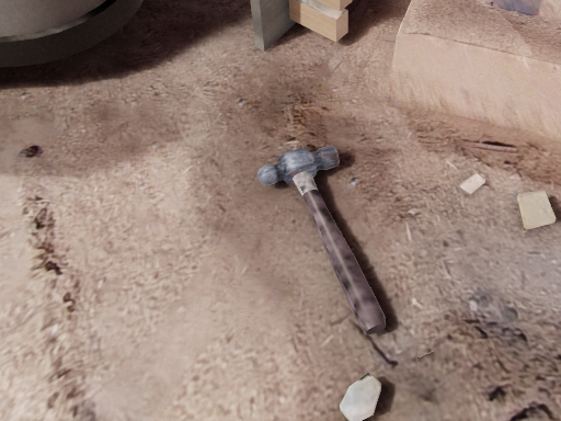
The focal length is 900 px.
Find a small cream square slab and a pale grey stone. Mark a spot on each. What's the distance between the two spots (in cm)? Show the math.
Small cream square slab: at (536, 207), depth ≈ 98.7 cm
Pale grey stone: at (352, 402), depth ≈ 86.4 cm
Difference across the image ≈ 28.3 cm
Depth difference = 98.7 - 86.4 = 12.3 cm
Straight-line distance = √(difference across the image² + depth difference²) = √(28.3² + 12.3²) = 30.9 cm
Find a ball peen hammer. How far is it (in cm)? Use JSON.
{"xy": [301, 165], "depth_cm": 102.0}
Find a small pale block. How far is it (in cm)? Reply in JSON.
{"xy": [468, 184], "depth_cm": 101.5}
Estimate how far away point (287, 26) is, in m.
1.189
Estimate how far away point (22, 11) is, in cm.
103.0
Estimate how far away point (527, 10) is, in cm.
100.4
